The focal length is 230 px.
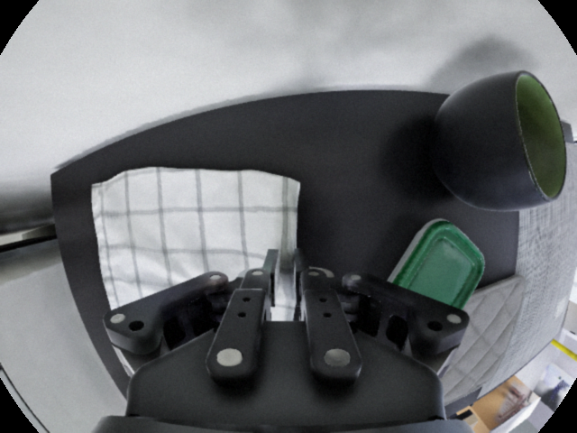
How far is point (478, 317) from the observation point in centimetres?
18.6

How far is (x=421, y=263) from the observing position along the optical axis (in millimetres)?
155

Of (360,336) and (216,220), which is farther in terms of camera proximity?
(216,220)

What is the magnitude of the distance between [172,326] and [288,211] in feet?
0.325

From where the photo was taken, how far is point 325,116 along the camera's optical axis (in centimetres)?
17.5

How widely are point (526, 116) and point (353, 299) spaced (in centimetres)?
21.0

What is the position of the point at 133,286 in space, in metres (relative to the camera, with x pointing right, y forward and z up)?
(-0.153, 0.182, -0.069)

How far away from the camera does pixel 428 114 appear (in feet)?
0.570

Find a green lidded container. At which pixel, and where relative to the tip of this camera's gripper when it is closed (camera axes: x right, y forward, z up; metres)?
[398, 270], offset (0.085, 0.011, -0.011)

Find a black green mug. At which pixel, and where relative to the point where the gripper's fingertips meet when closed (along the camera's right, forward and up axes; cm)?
[488, 131], offset (11.7, -5.8, 8.0)

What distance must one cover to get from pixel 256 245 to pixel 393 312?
0.113m

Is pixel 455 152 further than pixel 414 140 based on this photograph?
No

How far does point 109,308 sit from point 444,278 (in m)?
0.349

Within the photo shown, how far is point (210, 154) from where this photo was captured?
7.01 inches

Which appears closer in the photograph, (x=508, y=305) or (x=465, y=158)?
(x=465, y=158)

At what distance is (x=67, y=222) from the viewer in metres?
0.184

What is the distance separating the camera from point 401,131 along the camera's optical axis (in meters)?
0.176

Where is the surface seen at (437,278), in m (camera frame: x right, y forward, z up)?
(0.123, 0.156, -0.051)

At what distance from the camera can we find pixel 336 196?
0.182 m
